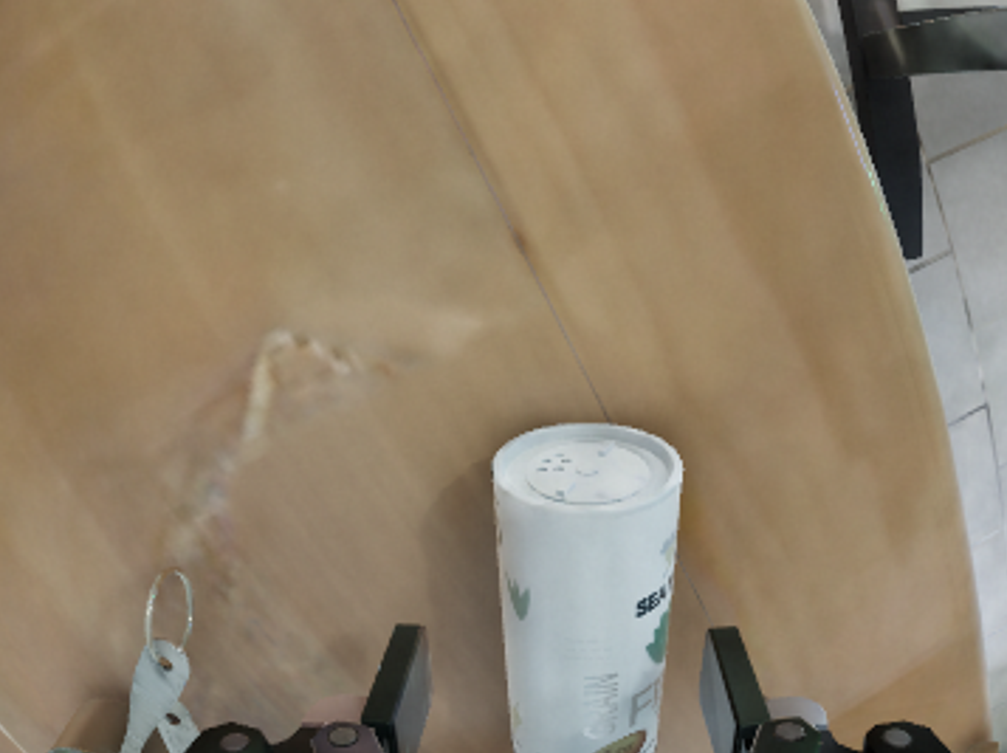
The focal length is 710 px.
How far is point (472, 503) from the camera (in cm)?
17.8
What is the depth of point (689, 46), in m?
0.142
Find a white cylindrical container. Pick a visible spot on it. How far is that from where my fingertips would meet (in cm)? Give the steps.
Where the fingertips would meet: at (568, 652), depth ≈ 15.7 cm
White cylindrical container: at (579, 517), depth ≈ 13.2 cm
Forward = object depth - fingertip depth = 13.2 - 15.7 = -2.5 cm
Right of the fingertips ≈ 0.2 cm
Down from the fingertips ≈ -3.9 cm
Total distance = sqrt(forward^2 + right^2 + down^2) = sqrt((-2.5)^2 + 0.2^2 + (-3.9)^2) = 4.6 cm
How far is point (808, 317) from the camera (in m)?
0.163
